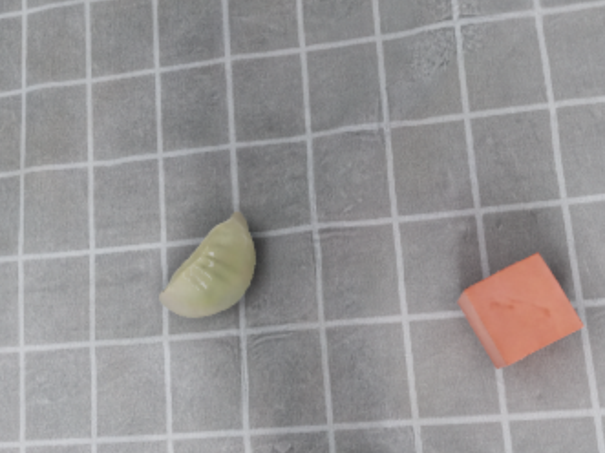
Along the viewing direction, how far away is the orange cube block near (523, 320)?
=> Around 0.300 m.
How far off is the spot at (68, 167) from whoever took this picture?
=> 0.379 m, roughly.
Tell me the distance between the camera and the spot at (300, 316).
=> Roughly 0.344 m from the viewpoint.
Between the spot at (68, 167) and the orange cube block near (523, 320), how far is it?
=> I'd say 0.239 m.
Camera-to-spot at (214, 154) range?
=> Close to 0.371 m.
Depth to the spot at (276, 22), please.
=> 0.386 m from the camera.
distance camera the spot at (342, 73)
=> About 0.373 m from the camera.
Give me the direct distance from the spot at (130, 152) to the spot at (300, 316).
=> Around 0.126 m.
